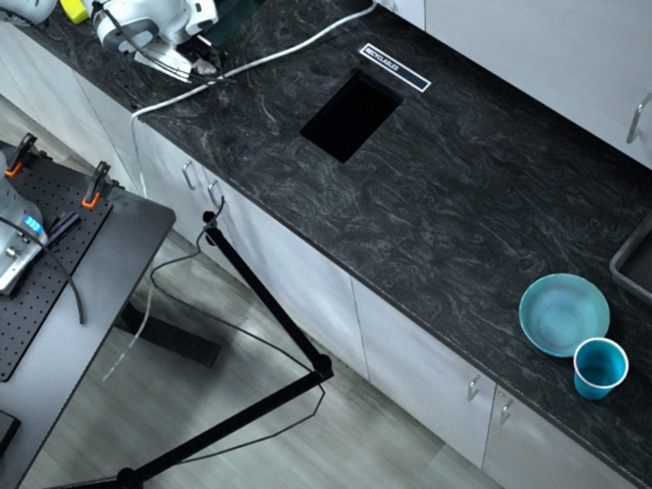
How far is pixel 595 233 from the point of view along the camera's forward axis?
81.09 inches

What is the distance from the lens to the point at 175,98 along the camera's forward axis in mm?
2286

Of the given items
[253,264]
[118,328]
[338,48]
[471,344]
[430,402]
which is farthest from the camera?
[118,328]

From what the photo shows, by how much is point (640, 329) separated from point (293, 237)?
751 mm

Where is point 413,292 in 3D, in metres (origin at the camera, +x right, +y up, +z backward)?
(0.177, -0.096, -2.042)

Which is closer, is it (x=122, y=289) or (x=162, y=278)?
(x=122, y=289)

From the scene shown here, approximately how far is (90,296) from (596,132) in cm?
113.2

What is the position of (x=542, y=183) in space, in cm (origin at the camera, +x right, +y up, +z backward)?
(45.1, 12.7, -212.1)

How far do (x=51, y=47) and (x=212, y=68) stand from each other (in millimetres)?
464

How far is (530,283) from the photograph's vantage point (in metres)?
2.026

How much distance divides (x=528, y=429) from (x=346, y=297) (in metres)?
0.496

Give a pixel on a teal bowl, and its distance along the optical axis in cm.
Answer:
[559,306], 199.5 cm

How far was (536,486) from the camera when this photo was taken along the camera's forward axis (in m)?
2.405

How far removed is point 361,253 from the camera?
6.862 feet

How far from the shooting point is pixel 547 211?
2092 millimetres

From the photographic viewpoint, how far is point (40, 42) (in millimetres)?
2443

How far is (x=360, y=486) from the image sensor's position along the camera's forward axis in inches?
108.12

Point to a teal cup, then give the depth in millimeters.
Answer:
[609,369], 1902 millimeters

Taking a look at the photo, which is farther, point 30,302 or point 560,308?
point 30,302
